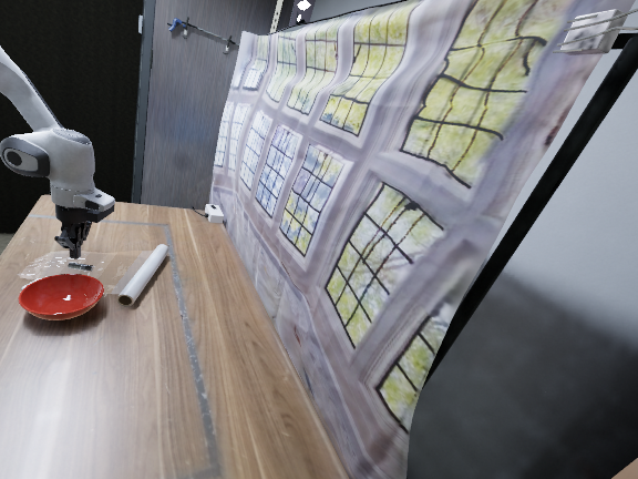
The cling film roll at (139, 285) is at a depth of 83.9 centimeters.
The camera is separated from the surface at (141, 375) by 64.7 centimeters.
A straight line from the cling film roll at (139, 285) to the red dish at (60, 301) would be 18.1 centimeters long.
The direct distance between the surface at (255, 151) and the surface at (605, 383) works out to 133.2 centimeters.
The red dish at (60, 301) is at a depth of 74.1 centimeters.
Seen from the camera, the surface at (255, 151) lies at a depth of 110.0 centimeters.
